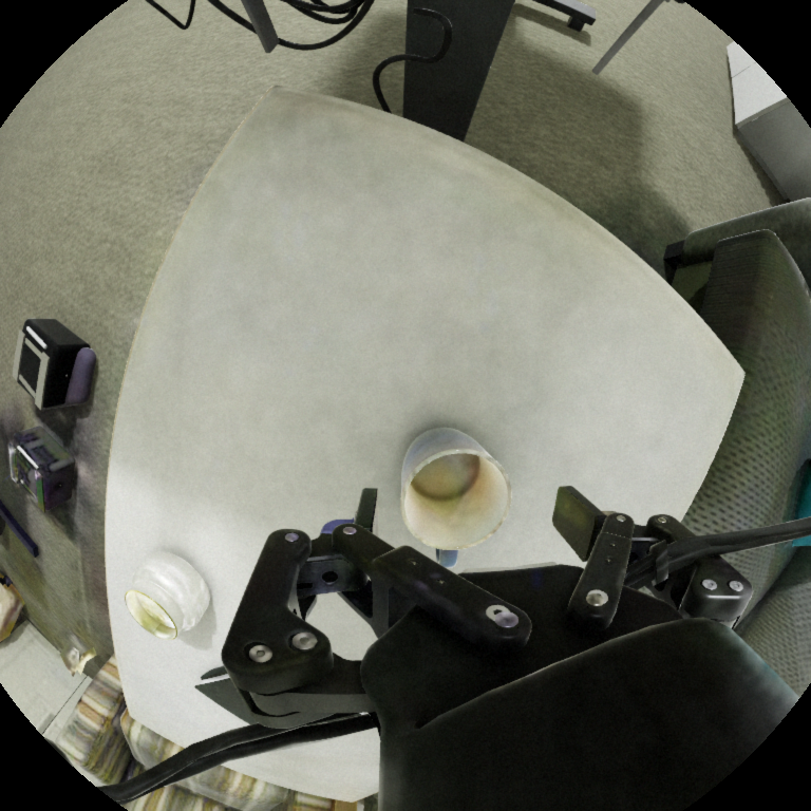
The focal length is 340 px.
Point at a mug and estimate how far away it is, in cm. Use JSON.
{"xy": [435, 481], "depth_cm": 23.6}
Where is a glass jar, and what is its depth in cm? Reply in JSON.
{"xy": [155, 605], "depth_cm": 21.5}
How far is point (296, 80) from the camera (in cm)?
54.0
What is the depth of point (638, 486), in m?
0.252
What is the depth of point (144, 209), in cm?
58.2
